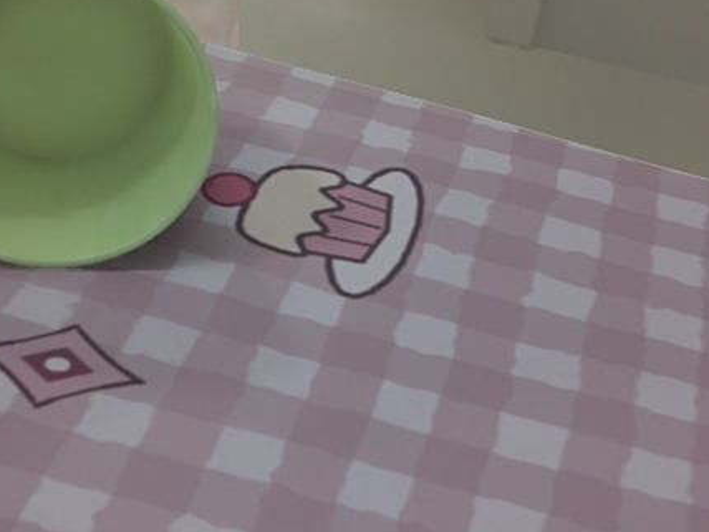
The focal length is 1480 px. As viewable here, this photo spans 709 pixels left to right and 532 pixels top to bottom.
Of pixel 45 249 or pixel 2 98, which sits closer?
pixel 45 249

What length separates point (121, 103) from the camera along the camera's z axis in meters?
0.33

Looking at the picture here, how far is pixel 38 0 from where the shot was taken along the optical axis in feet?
1.04

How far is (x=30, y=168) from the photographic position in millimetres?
329

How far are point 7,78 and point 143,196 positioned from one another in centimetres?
4.3

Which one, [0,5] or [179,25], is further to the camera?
[0,5]

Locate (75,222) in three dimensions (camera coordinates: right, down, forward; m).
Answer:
(-0.060, -0.009, 0.314)

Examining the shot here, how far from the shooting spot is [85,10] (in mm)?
321

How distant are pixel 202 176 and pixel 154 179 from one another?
0.064ft

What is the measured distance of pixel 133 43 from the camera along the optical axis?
0.33 meters

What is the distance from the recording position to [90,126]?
1.092ft

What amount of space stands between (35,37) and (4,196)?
1.41 inches

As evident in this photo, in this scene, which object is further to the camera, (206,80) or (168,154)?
(168,154)

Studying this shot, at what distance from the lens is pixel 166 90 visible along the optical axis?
32.9 cm

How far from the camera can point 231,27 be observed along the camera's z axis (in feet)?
1.94

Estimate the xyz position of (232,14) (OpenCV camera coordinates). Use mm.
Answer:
(-49, -101, 589)

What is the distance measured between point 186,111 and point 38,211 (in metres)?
0.04

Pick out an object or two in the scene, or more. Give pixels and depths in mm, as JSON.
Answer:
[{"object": "light green cup", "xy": [68, 42], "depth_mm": 323}]
